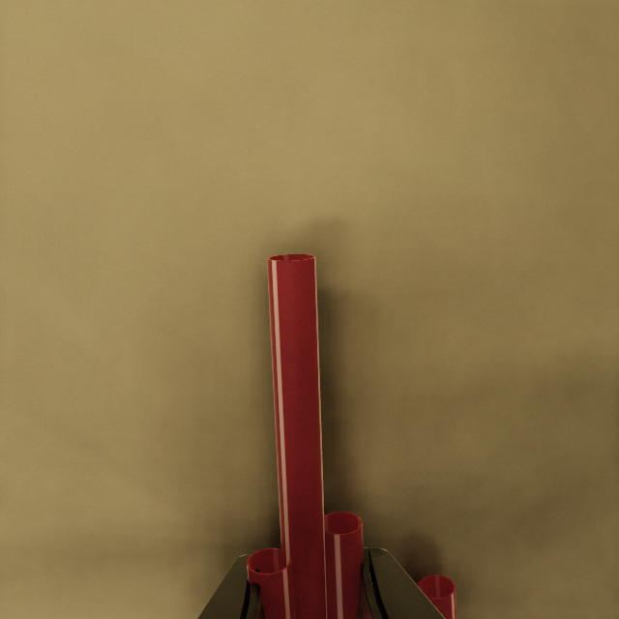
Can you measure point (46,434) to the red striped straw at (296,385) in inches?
1.8 inches

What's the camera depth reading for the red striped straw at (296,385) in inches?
3.1 inches

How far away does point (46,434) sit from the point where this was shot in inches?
3.8 inches

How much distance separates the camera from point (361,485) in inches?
4.0 inches

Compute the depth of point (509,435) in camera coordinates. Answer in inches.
3.9 inches

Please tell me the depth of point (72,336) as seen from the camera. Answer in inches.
3.7 inches

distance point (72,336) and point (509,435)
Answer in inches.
2.8 inches

